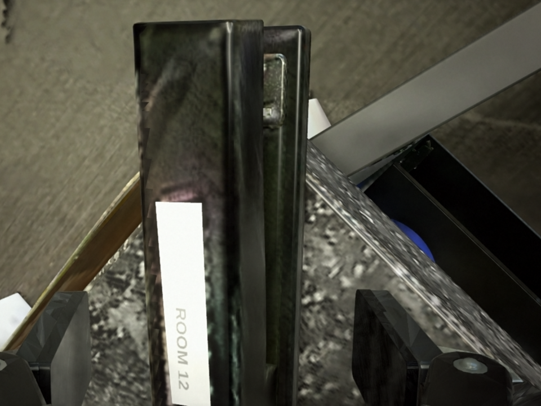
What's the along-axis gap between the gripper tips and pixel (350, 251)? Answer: The fingertips would draw level with pixel (350, 251) after a forward move of 5.0 centimetres.
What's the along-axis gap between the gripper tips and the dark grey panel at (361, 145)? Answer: The fingertips would draw level with the dark grey panel at (361, 145) after a forward move of 8.9 centimetres.
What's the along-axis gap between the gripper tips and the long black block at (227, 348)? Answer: The fingertips would draw level with the long black block at (227, 348) after a forward move of 1.3 centimetres.
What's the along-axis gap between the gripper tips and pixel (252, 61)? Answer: The fingertips would draw level with pixel (252, 61) after a forward move of 1.6 centimetres.
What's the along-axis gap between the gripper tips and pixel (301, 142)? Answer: The fingertips would draw level with pixel (301, 142) after a forward move of 4.8 centimetres.
